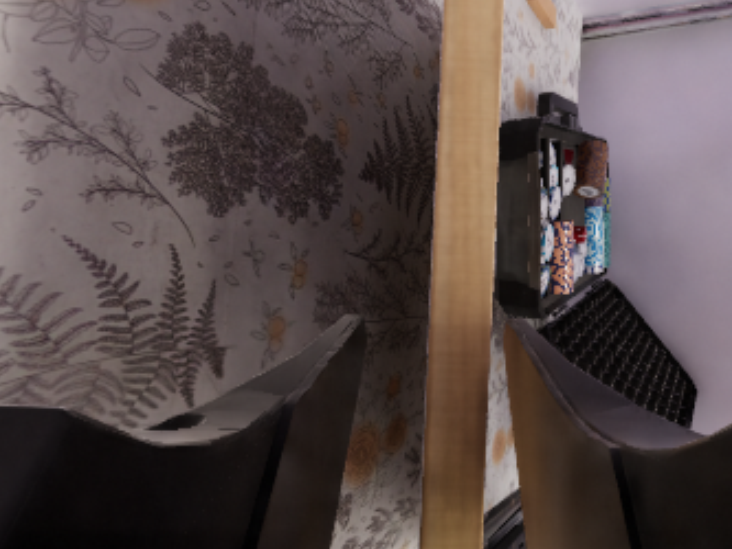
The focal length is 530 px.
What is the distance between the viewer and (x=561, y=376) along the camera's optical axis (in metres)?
0.099

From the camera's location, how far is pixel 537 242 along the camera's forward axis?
507mm

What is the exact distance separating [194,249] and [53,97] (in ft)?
0.269

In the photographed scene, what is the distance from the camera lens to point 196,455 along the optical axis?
63mm

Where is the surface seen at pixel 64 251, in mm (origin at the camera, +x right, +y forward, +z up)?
(-110, 225, 10)

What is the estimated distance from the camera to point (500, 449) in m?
0.588

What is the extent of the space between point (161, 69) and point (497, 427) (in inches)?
19.07

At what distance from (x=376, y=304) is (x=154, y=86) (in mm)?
201

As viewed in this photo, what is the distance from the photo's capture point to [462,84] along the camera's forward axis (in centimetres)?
12.8

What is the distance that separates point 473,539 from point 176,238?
189 millimetres

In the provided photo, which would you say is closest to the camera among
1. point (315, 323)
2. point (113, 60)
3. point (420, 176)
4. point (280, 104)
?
point (113, 60)

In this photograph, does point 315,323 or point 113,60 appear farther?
point 315,323

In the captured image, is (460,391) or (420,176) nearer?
(460,391)

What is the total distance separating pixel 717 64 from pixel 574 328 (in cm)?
51.7

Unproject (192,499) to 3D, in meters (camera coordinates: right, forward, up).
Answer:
(-0.018, 0.063, -0.024)

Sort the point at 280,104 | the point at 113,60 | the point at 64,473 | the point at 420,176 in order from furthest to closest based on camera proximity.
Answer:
the point at 420,176 → the point at 280,104 → the point at 113,60 → the point at 64,473

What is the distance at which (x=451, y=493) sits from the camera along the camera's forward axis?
5.15 inches

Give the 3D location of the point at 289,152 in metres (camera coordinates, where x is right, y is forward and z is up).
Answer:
(-0.040, 0.310, 0.071)

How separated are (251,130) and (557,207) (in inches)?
16.11

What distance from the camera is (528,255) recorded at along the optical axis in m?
0.516

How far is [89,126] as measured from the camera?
228 mm

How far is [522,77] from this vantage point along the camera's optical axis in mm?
590

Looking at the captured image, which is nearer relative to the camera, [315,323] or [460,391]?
[460,391]
